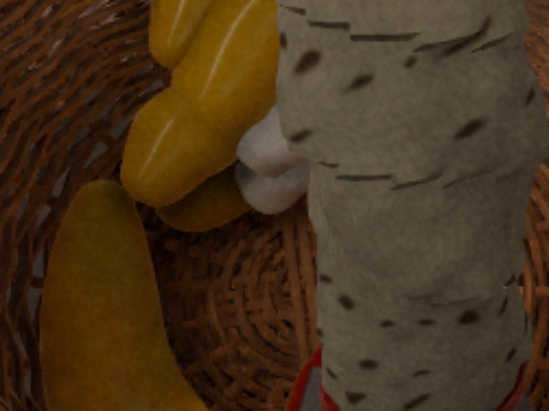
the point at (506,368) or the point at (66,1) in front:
The point at (506,368).
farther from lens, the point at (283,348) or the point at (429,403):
The point at (283,348).
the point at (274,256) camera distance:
305 millimeters.
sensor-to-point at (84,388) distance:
256 millimeters.
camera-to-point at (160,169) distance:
269 millimeters.
